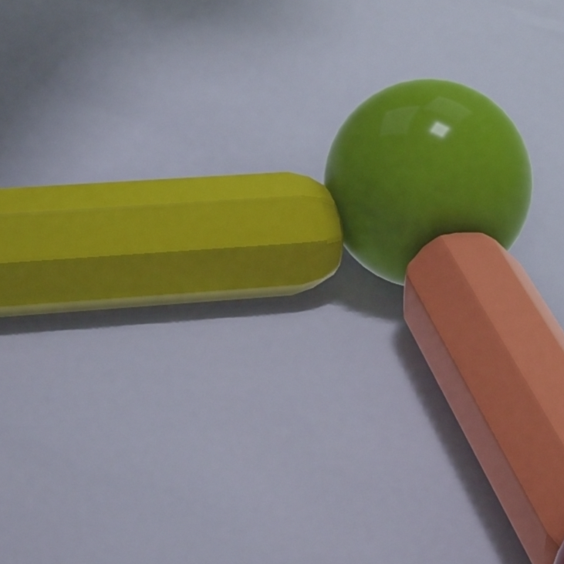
### Distance, the yellow stick at x=78, y=224 to the orange stick at x=468, y=332?
1) 9.6cm
2) 4.2cm
3) 2.8cm
4) 6.3cm
4

### how much further is the green ball at x=434, y=173 than the surface at x=555, y=540 from the cam
1) 6.4cm
2) 2.0cm
3) 11.4cm
4) 3.6cm
1

### What's the distance to the yellow stick at x=78, y=224 from the camera position?
1) 152.3cm
2) 34.8cm
3) 72.8cm
2

### How far from the green ball at x=434, y=173 is the surface at x=529, y=357?
1) 4.6cm
2) 2.1cm
1

### Tell me the distance between the camera and the orange stick at x=468, y=332.
1) 90.0cm
2) 54.3cm
3) 149.2cm
4) 32.7cm
4

### From this vantage point, how far off is the surface at x=197, y=233?
1) 8.1cm
2) 16.9cm
3) 35.2cm
3

### What distance separates the surface at x=468, y=139 from the surface at x=291, y=265?
1) 3.4cm
2) 1.9cm
1

### Estimate the distance between the camera and the surface at x=468, y=139.
1) 134.4cm
2) 35.3cm
3) 68.9cm
4) 262.2cm
2

